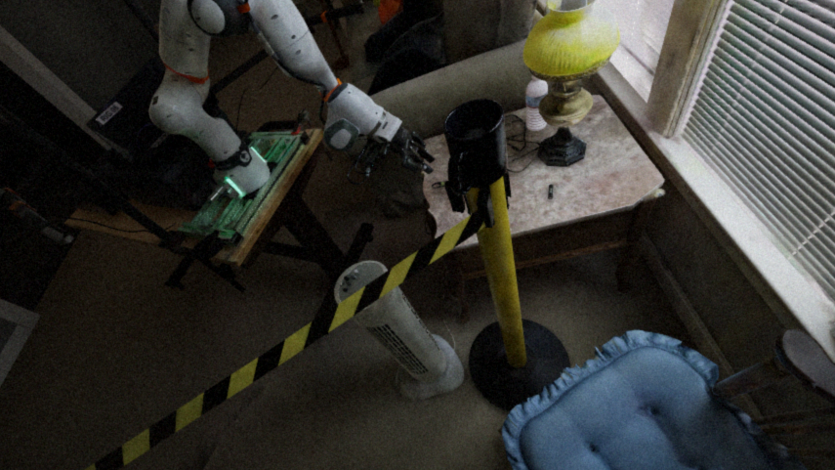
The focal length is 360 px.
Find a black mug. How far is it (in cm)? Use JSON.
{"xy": [462, 130], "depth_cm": 54.9}
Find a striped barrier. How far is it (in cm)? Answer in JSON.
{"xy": [215, 394], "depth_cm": 56.8}
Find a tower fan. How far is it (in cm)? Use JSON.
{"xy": [407, 341], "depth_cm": 103.8}
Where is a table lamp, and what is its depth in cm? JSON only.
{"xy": [573, 99], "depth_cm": 95.5}
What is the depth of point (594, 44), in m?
0.792
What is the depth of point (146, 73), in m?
1.202
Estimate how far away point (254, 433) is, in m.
1.544
